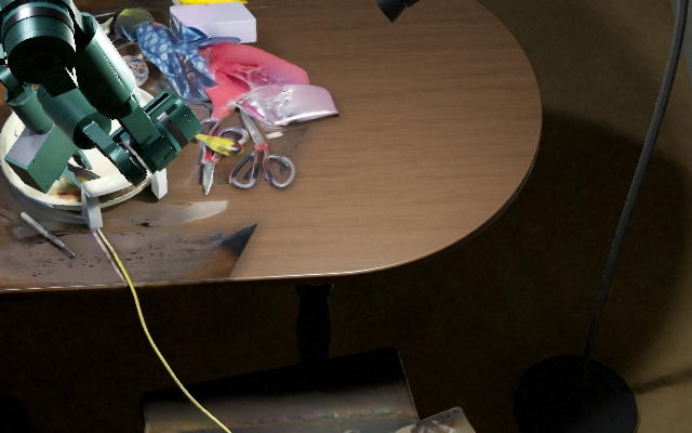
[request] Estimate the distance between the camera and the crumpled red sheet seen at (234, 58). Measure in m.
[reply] about 2.45 m
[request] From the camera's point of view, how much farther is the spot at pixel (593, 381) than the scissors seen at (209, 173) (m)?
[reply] about 0.63 m
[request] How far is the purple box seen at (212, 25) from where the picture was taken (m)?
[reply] about 2.47 m
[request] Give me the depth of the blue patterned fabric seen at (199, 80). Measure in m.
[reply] about 2.44 m
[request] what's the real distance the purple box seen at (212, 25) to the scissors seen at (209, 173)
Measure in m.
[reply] about 0.28 m
